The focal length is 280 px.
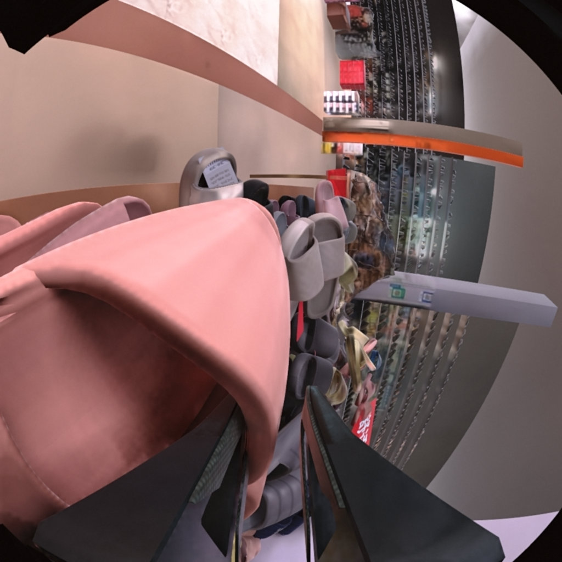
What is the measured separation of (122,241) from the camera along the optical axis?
0.202 ft

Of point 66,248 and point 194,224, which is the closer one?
point 66,248

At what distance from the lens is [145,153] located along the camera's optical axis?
3.957ft

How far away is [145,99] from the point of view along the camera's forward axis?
3.576 feet

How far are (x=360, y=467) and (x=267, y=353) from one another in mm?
38

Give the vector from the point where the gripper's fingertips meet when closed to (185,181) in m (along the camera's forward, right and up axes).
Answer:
(0.225, -0.117, 0.168)

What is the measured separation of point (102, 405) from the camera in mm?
72

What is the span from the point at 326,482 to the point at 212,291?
0.161 feet

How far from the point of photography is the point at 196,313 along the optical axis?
0.188 ft

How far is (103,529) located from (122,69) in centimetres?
152.6

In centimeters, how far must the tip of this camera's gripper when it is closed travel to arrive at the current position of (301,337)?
57.8

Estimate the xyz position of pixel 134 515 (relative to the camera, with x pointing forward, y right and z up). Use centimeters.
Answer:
(2.9, -2.3, -3.7)

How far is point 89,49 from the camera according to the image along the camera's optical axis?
2.270ft

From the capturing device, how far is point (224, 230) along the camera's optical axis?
0.09 metres

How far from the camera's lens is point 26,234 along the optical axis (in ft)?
0.34

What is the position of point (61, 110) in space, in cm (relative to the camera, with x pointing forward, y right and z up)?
(71.0, -86.0, 67.1)

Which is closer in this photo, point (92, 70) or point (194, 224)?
point (194, 224)

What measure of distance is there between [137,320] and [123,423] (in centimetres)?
5.7

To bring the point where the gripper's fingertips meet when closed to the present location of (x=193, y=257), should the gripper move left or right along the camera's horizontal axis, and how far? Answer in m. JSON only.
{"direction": "left", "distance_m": 0.020}

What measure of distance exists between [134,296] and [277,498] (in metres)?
0.55

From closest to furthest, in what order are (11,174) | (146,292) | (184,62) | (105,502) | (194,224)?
1. (105,502)
2. (146,292)
3. (194,224)
4. (11,174)
5. (184,62)

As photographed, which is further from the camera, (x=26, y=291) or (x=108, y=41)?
(x=108, y=41)

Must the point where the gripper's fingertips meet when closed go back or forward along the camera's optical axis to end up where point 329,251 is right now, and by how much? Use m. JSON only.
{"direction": "forward", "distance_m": 0.456}

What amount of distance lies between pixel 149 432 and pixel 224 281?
7.6 centimetres

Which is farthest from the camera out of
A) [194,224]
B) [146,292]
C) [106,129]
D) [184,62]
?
[184,62]

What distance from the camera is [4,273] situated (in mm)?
98

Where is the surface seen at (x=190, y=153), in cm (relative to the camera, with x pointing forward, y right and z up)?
(153.6, -55.5, 78.4)
